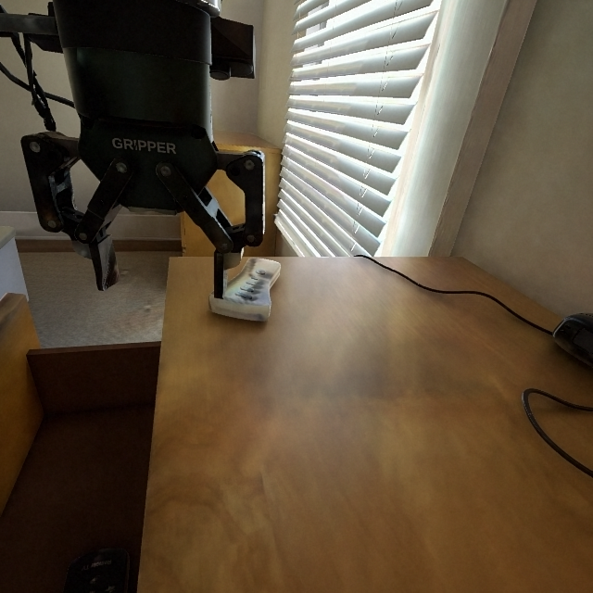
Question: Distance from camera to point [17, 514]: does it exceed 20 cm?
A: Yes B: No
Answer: A

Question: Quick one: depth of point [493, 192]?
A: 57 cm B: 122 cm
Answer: A

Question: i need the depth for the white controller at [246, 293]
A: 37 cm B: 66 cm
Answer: A

